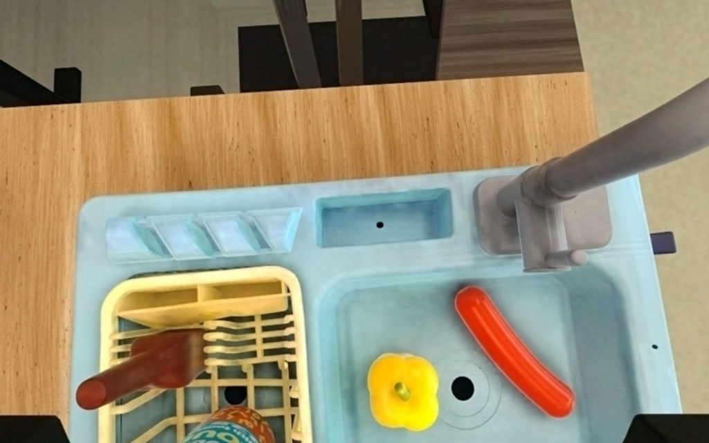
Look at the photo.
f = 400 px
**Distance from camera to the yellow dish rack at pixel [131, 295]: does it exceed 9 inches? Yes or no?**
yes

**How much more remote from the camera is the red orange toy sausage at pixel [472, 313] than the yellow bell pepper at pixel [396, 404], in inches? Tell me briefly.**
1.5 inches more distance.

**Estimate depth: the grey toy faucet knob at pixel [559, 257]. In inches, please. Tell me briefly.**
Estimated at 7.8 inches.

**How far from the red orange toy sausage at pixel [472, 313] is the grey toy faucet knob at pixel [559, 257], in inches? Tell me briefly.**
4.3 inches or so.

